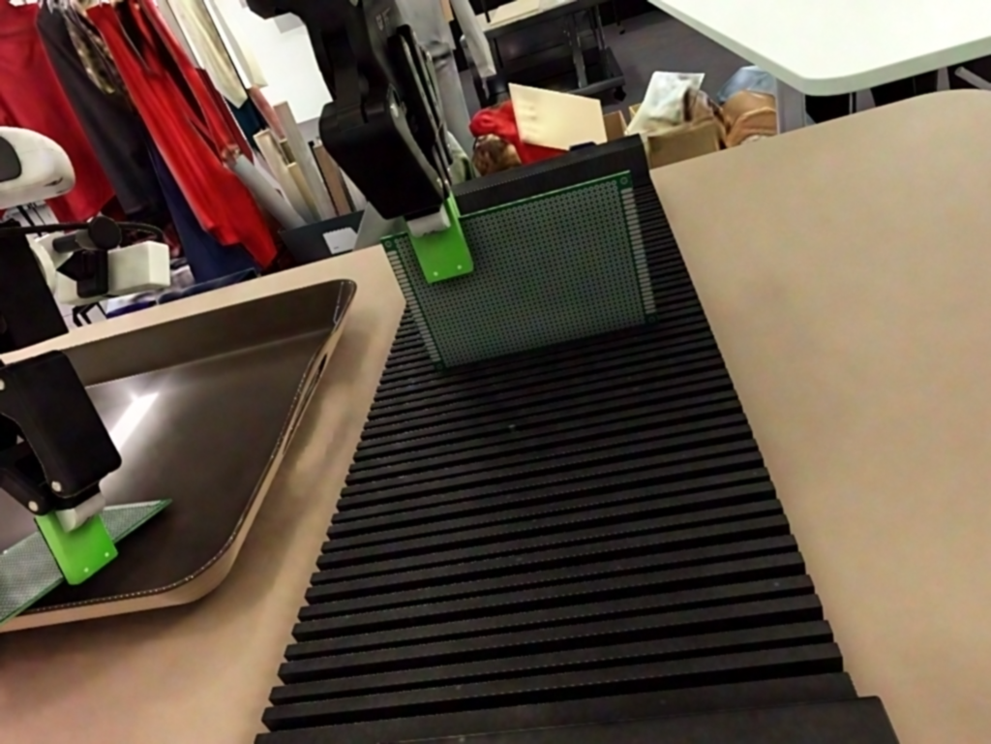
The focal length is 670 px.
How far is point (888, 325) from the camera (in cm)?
32.4
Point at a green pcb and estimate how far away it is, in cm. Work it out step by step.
Pixel: (539, 266)
Edge pixels: (409, 310), (644, 246)
Apparent size = sqrt((644 - 409)^2 + (310 - 246)^2) = 244 px
Physical size ≈ 12.0 cm
Depth = focal length * physical size / apparent size = 670 * 12.0 / 244 = 33.0 cm
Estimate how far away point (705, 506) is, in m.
0.238
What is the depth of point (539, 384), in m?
0.328
